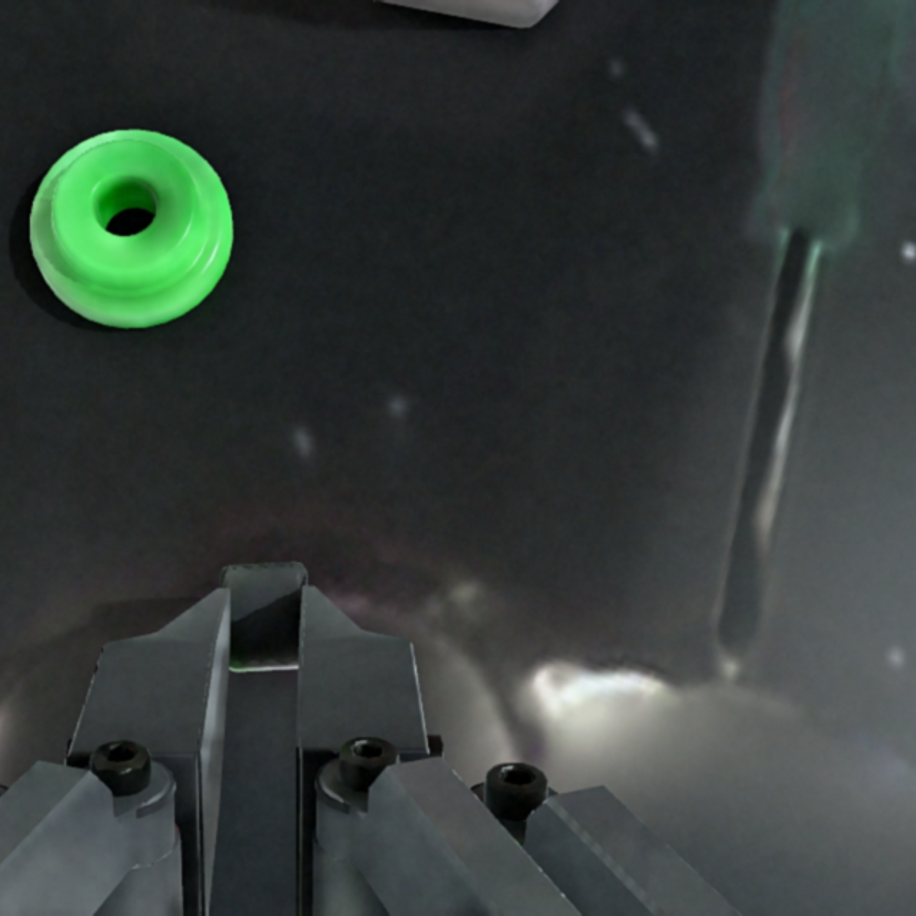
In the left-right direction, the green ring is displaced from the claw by 3.0 cm left.
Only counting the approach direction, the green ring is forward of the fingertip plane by 4.1 cm.
